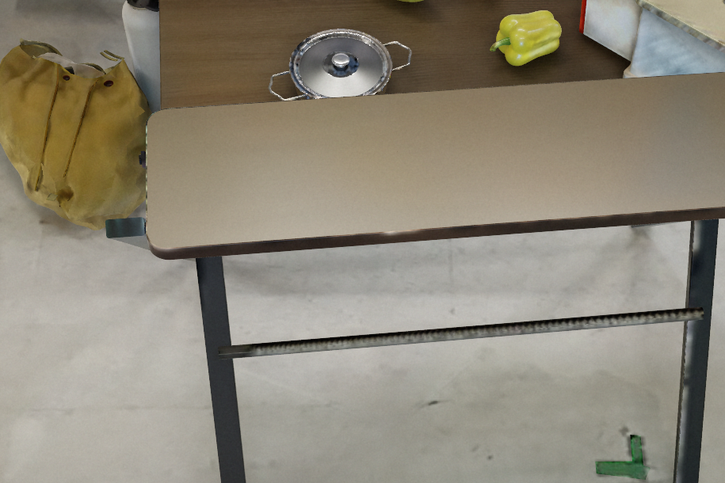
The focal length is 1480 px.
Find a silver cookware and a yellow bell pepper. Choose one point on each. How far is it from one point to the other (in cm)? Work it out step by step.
Silver cookware: at (343, 52), depth ≈ 143.9 cm
Yellow bell pepper: at (520, 46), depth ≈ 144.7 cm
Gap in the image plane ≈ 17.3 cm
Depth gap = 144.7 − 143.9 = 0.8 cm
Distance = √(gap in the image plane² + depth gap²) = √(17.3² + 0.8²) = 17.3 cm
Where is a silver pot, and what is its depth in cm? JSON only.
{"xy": [302, 96], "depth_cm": 141.6}
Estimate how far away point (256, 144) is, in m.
1.240
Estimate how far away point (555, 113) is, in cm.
126.8
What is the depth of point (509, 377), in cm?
208.0
